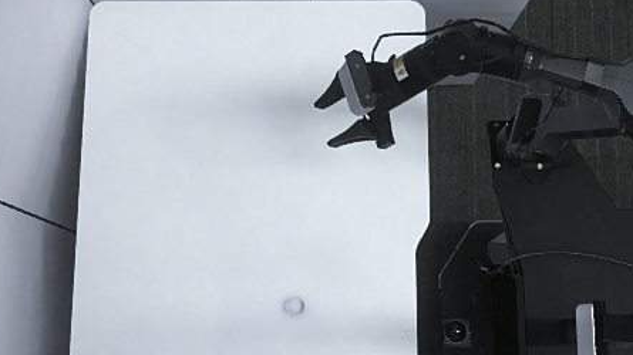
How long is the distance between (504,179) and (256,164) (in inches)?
16.49

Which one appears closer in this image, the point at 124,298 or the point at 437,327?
the point at 124,298

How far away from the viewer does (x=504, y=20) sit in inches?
72.21

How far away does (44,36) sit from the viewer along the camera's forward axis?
1467 millimetres

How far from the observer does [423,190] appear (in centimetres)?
157.9

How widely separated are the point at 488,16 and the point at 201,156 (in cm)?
64.4

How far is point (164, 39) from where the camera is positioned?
1.63m

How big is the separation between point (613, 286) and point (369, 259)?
15.68 inches

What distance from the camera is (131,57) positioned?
162.2 cm

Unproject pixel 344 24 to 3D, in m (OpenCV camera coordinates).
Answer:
(0.050, -0.271, 1.630)

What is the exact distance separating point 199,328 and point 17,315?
0.989 feet

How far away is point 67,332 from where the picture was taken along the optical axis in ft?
6.00

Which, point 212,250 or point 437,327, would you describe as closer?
point 212,250

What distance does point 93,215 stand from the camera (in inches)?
62.03

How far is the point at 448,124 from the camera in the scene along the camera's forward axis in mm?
2350

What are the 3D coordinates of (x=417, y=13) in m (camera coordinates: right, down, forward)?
(0.179, -0.292, 1.632)

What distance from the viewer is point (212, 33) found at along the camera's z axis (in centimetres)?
162.9

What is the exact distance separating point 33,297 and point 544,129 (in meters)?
0.91

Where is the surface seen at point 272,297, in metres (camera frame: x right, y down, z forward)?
(-0.074, 0.200, 1.550)

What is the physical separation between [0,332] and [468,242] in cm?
109.6
